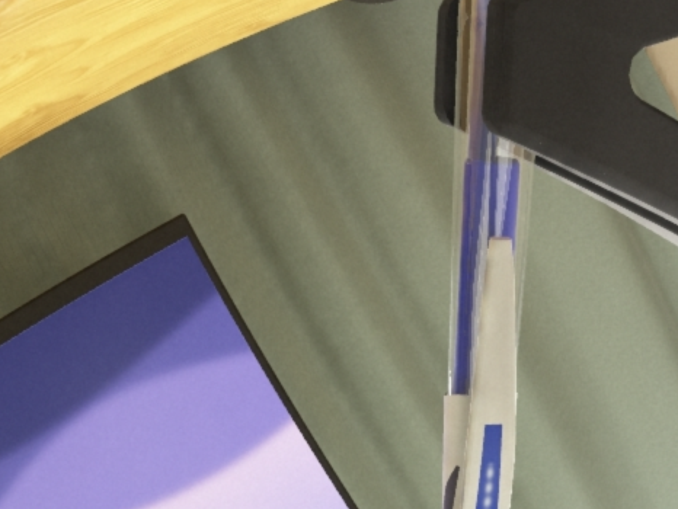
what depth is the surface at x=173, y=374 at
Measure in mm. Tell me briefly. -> Depth: 494 mm.
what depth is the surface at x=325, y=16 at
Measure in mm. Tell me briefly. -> Depth: 694 mm.
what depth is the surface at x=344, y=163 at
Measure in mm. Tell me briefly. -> Depth: 713 mm.
